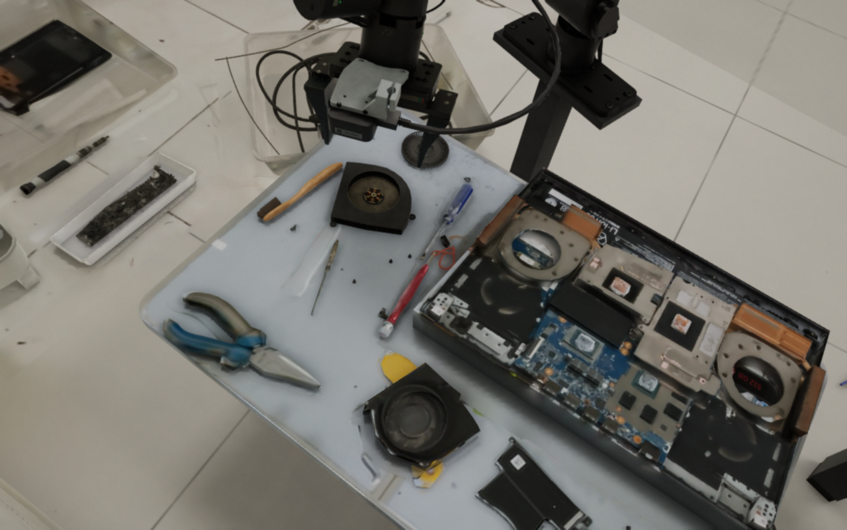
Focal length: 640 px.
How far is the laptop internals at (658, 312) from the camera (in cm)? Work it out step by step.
Physical size: about 36.4 cm
Edge pixels: (493, 218), (816, 402)
Size in pixels = sqrt((816 - 493)^2 + (402 - 218)^2) = 372 px
Depth = focal length * physical size / size in pixels = 640 * 36.4 / 372 = 62.6 cm
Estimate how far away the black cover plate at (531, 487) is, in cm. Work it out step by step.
Physical size: about 5.6 cm
Edge pixels: (509, 523), (549, 478)
Size in pixels = sqrt((549 - 509)^2 + (523 - 478)^2) = 60 px
Depth = focal length * physical size / size in pixels = 640 * 5.6 / 60 = 59.7 cm
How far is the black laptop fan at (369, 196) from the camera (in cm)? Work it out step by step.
Physical size: about 8.5 cm
Edge pixels: (337, 193), (411, 202)
Size in pixels = sqrt((411 - 337)^2 + (202 - 193)^2) = 75 px
Depth = focal length * physical size / size in pixels = 640 * 8.5 / 75 = 72.5 cm
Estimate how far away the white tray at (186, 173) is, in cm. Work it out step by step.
Physical size: about 22.2 cm
Edge pixels: (67, 253), (180, 163)
Size in pixels = sqrt((180 - 67)^2 + (253 - 163)^2) = 144 px
Depth = focal length * physical size / size in pixels = 640 * 22.2 / 144 = 98.7 cm
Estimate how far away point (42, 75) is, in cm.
113.9
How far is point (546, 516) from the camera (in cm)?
57.5
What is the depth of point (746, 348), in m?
0.655
